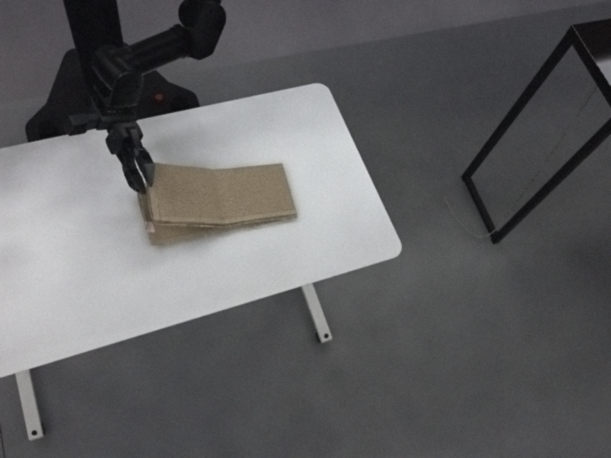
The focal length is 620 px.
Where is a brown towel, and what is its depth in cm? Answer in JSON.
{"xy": [193, 199], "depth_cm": 156.0}
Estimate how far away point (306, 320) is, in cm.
236.1
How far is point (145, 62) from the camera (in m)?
1.49
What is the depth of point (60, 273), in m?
1.50
